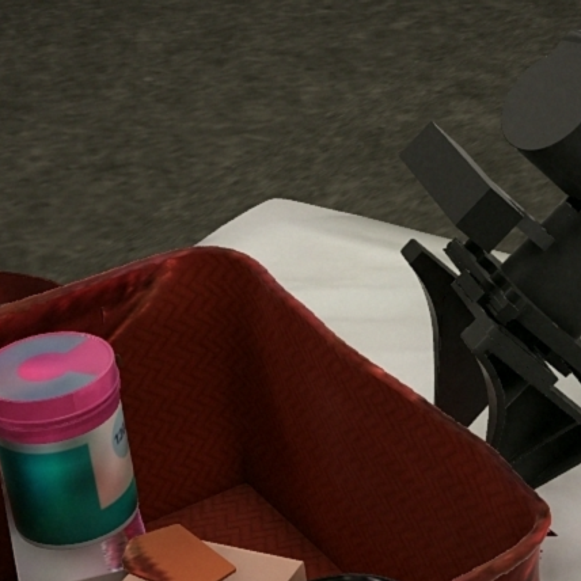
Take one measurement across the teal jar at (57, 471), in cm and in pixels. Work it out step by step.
Physical size ≈ 6.7 cm
Edges: (4, 483), (130, 457)
Size in pixels = sqrt((130 - 4)^2 + (483 - 457)^2) = 129 px
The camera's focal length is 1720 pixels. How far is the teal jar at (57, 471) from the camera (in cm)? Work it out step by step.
Distance = focal length * physical size / size in pixels = 1720 * 6.7 / 129 = 89.3 cm
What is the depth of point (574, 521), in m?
1.024
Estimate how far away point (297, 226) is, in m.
1.424
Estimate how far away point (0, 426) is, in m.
0.876
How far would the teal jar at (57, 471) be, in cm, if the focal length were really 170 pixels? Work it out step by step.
Distance = focal length * physical size / size in pixels = 170 * 6.7 / 129 = 8.8 cm
